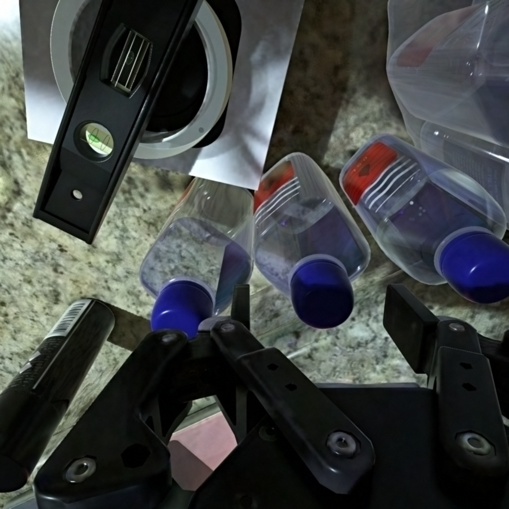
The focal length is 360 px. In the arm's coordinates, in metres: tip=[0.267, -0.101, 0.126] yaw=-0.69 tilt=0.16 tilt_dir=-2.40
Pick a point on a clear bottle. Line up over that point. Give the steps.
Clear bottle: at (413, 204)
Going straight down, the gripper lands at: (307, 265)
Gap right in the picture ≈ 0.056 m
Gap up in the picture ≈ 0.031 m
Picture right, in the arm's axes = (cos(yaw), sin(yaw)) = (cos(-0.69), sin(-0.69)) = (0.771, -0.637)
Picture up, in the arm's axes = (-sin(yaw), cos(yaw)) = (0.637, 0.771)
Move = gap right × picture right + gap up × picture up = 0.056 × (0.771, -0.637) + 0.031 × (0.637, 0.771) = (0.063, -0.012) m
Target = tip + move = (0.267, -0.101) + (0.063, -0.012) = (0.330, -0.113) m
Distance to move = √(0.063² + (-0.012)²) = 0.064 m
Lined up to begin with (within 0.02 m)? 0.064 ≥ 0.02, so no
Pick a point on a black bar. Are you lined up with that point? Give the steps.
Black bar: at (162, 28)
Going straight down, the gripper lands at: (307, 265)
Gap right in the picture ≈ -0.077 m
Gap up in the picture ≈ 0.112 m
Picture right, in the arm's axes = (cos(yaw), sin(yaw)) = (cos(-0.69), sin(-0.69)) = (0.771, -0.637)
Picture up, in the arm's axes = (-sin(yaw), cos(yaw)) = (0.637, 0.771)
Move = gap right × picture right + gap up × picture up = -0.077 × (0.771, -0.637) + 0.112 × (0.637, 0.771) = (0.012, 0.135) m
Target = tip + move = (0.267, -0.101) + (0.012, 0.135) = (0.279, 0.034) m
Distance to move = √(0.012² + 0.135²) = 0.136 m
Lined up (within 0.02 m)? 0.136 ≥ 0.02, so no
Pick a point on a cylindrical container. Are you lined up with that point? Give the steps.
Cylindrical container: at (44, 369)
Going straight down, the gripper lands at: (307, 265)
Gap right in the picture ≈ -0.203 m
Gap up in the picture ≈ -0.130 m
Picture right, in the arm's axes = (cos(yaw), sin(yaw)) = (cos(-0.69), sin(-0.69)) = (0.771, -0.637)
Picture up, in the arm's axes = (-sin(yaw), cos(yaw)) = (0.637, 0.771)
Move = gap right × picture right + gap up × picture up = -0.203 × (0.771, -0.637) + (-0.130) × (0.637, 0.771) = (-0.239, 0.029) m
Target = tip + move = (0.267, -0.101) + (-0.239, 0.029) = (0.028, -0.072) m
Distance to move = √((-0.239)² + 0.029²) = 0.241 m
Lined up (within 0.02 m)? 0.241 ≥ 0.02, so no
